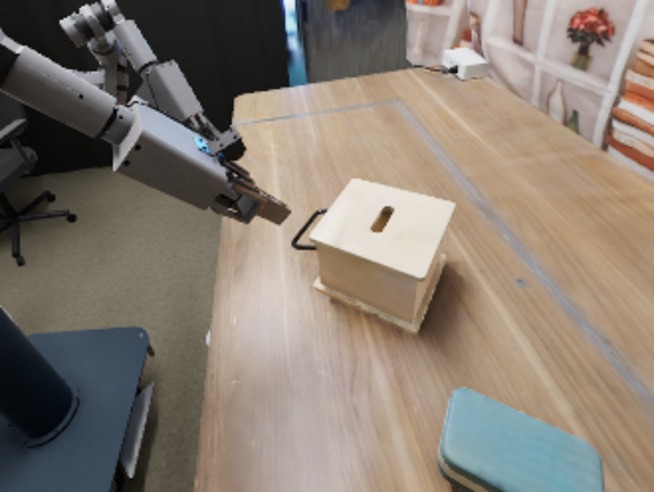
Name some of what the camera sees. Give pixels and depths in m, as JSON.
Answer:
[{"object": "small teal case", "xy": [506, 451], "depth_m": 0.428}, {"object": "white power outlet box", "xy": [474, 68], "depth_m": 1.070}, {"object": "light wooden box", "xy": [401, 274], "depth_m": 0.487}]

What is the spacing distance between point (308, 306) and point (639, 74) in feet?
2.185

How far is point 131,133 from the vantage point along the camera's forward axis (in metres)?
0.270

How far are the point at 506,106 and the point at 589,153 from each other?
9.10 inches

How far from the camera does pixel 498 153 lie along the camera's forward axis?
83.5cm

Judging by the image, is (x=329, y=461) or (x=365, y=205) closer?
(x=329, y=461)

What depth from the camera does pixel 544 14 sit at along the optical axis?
0.828 metres

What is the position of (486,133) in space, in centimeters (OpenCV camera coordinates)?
(32.8, -27.1, 89.1)

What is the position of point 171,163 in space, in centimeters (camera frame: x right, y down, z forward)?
(-13.5, -7.2, 28.4)

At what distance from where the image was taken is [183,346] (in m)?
1.509

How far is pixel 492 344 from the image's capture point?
0.552m

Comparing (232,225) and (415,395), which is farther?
(232,225)

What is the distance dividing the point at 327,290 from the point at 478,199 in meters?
0.339

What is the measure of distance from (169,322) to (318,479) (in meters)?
1.323

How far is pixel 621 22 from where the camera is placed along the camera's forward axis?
69.6cm

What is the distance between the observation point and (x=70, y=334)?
48.89 inches

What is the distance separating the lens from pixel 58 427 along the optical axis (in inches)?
40.92

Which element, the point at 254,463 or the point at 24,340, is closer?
the point at 254,463
